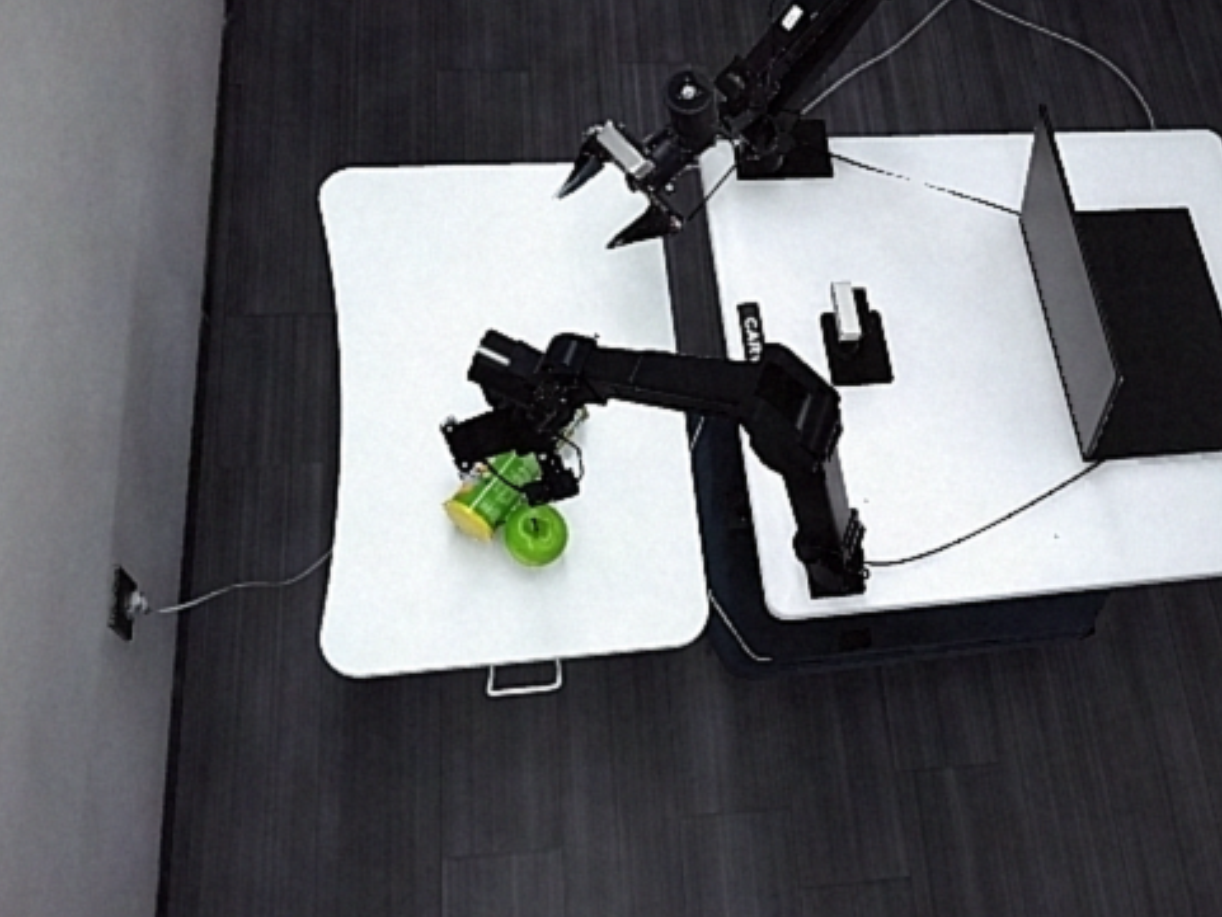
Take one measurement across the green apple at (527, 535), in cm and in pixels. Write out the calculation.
Actual size ≈ 7.8 cm
Edge pixels: (503, 535), (568, 535)
Size in pixels = 568 − 503 = 65 px
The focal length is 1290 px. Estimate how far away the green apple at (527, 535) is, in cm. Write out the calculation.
Depth = focal length × actual size / size in pixels = 1290 × 7.8 / 65 = 154.8 cm
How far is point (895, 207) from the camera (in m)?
1.808
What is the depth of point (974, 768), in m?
2.261
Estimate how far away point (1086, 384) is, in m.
1.592
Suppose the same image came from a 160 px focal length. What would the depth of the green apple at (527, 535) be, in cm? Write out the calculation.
Depth = focal length × actual size / size in pixels = 160 × 7.8 / 65 = 19.2 cm
